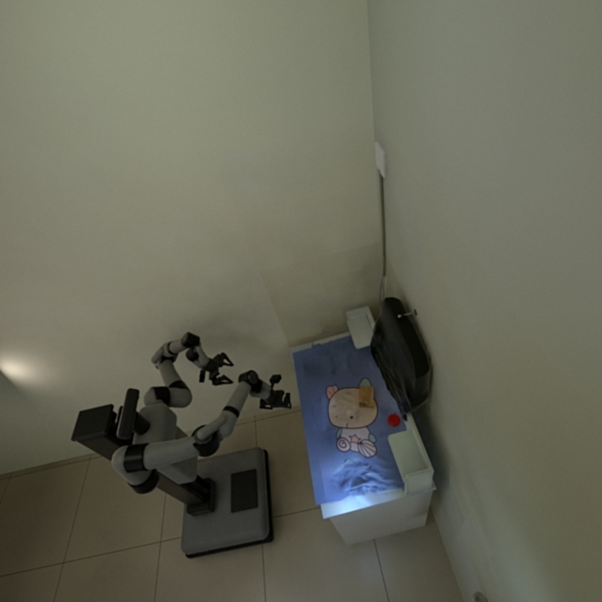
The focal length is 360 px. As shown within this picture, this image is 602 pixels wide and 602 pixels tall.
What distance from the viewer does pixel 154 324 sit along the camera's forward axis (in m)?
1.723

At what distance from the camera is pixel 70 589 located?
2033 mm

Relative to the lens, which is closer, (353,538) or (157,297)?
(157,297)

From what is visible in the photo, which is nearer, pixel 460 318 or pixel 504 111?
pixel 504 111

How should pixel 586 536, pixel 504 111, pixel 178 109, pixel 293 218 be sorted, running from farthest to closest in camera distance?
pixel 293 218
pixel 178 109
pixel 586 536
pixel 504 111

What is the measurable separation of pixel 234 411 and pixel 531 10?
125.5cm

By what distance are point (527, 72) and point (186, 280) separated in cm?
136.6

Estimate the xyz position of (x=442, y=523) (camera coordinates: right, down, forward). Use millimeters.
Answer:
(668, 1046, 1711)

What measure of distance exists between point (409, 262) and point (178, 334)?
1179mm

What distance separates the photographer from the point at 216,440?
122.6 cm

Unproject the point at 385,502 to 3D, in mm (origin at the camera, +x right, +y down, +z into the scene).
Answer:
(332, 790, 1422)

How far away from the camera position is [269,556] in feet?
6.380

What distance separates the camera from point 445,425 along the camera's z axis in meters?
1.228

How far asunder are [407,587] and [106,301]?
193.5 cm

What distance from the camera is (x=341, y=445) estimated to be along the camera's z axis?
5.012 ft

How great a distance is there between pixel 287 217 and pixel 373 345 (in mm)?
673

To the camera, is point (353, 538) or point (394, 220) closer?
point (394, 220)

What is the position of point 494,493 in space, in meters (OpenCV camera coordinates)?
(0.485, 0.482, 0.911)

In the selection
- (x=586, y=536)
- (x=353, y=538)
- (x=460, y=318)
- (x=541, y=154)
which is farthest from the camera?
(x=353, y=538)

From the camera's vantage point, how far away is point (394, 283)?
1.469 metres

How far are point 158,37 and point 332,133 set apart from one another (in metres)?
0.551

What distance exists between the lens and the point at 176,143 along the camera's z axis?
45.21 inches

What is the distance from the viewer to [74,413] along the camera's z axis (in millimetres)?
2175
